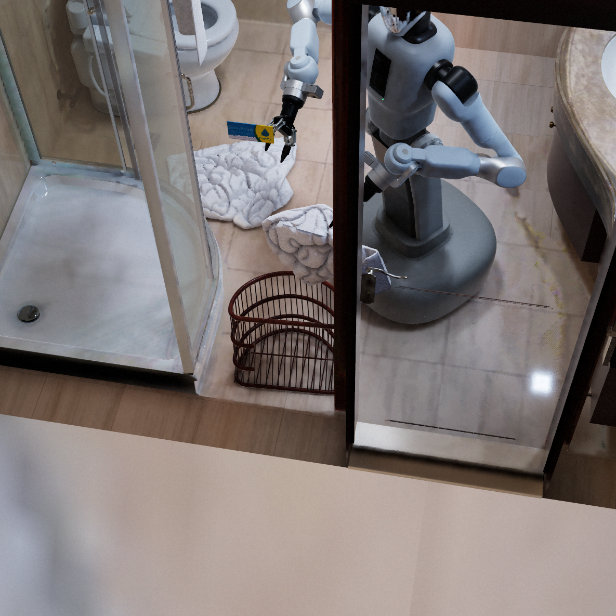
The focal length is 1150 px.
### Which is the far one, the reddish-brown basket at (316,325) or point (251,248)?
Point (251,248).

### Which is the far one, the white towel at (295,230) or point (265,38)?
Point (265,38).

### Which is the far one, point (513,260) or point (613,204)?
Point (513,260).

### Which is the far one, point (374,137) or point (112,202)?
Point (112,202).

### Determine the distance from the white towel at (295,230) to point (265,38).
Approximately 1.93 meters.

